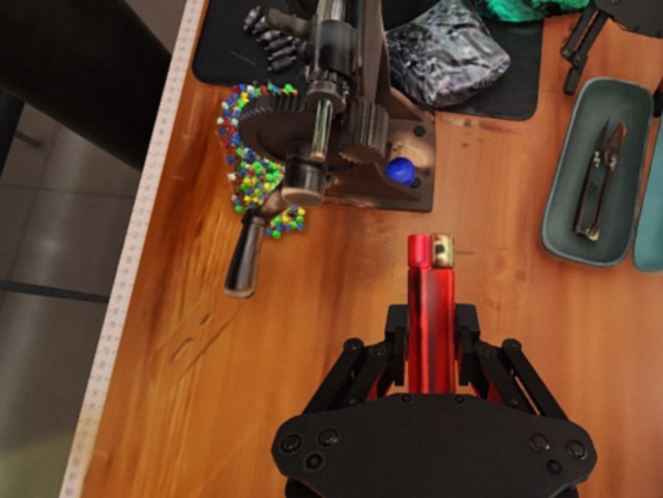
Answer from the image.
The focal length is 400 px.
[request] Tell me if the black winder at pixel (399, 138) is beyond 60 cm from the camera.
[reply] no
[request] Estimate, in the real 3D scene, the distance from the black winder at pixel (399, 138) to point (430, 327). Give it in centimeters.
[reply] 20.3 cm
[request] How far into the scene is point (453, 276), counting from the camera, in centimeters?
[reply] 16.8 cm
[request] Give me the range from the camera to point (430, 327). Give it in centimeters.
[reply] 16.7 cm
[request] If I'm looking through this camera, how far away is point (451, 242), in centimeters?
[reply] 16.9 cm
[request] In terms of distance from the camera, does point (39, 54) exceed point (581, 234)?
[reply] yes
[request] Find the distance between point (428, 363) and the camera. Give it in centimeters.
[reply] 16.5 cm
[request] what depth is point (561, 450) at
Give it in centimeters.
[reply] 9.6 cm
